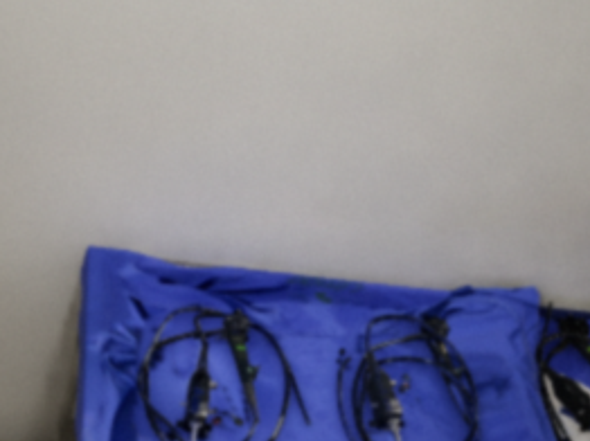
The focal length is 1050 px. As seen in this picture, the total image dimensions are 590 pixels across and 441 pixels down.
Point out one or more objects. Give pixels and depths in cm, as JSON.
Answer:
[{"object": "black endoscope connector", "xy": [383, 415], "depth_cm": 236.0}]

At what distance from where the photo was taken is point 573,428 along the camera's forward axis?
2535 mm

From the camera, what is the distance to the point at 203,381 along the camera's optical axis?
2.273 m

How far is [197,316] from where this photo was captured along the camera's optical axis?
2.459m

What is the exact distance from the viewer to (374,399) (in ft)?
7.898

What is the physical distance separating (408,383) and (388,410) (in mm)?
179

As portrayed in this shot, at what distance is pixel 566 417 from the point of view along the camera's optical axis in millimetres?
2558

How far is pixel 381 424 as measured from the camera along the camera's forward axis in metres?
2.383

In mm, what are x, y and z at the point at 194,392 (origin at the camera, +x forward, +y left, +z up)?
(2241, 216, -371)

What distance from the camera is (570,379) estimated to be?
260.4 centimetres

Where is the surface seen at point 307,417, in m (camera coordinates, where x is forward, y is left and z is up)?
(2.352, -0.027, -0.443)

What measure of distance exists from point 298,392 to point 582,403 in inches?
27.75

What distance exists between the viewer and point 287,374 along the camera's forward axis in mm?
2415

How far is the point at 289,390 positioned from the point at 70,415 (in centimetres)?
73.6
